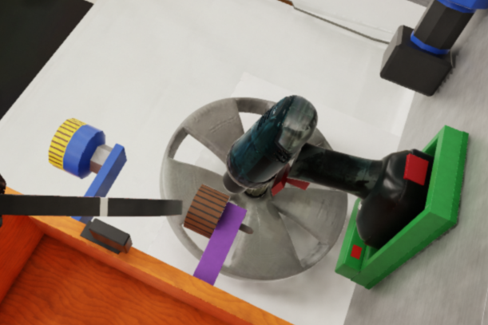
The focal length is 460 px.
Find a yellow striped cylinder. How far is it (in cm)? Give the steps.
Position in the image: (67, 152)
Opposite edges: (53, 137), (105, 161)
Size in pixels = √((105 - 53)² + (161 - 137)²) = 57 px
Physical size ≈ 4.8 cm
Depth = focal length · physical size / size in pixels = 460 · 4.8 / 57 = 38.7 cm
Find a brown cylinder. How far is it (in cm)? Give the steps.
Position in the image: (208, 212)
Opposite edges: (195, 232), (216, 189)
Size in pixels = √((216 - 195)² + (232 - 189)²) = 48 px
Physical size ≈ 4.0 cm
Depth = focal length · physical size / size in pixels = 460 · 4.0 / 48 = 38.3 cm
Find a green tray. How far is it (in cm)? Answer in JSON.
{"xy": [368, 272], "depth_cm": 44.0}
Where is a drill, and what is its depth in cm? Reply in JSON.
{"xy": [394, 179], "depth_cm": 38.2}
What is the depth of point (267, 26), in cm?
146.6
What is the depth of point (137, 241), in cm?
112.9
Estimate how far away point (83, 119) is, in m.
1.272
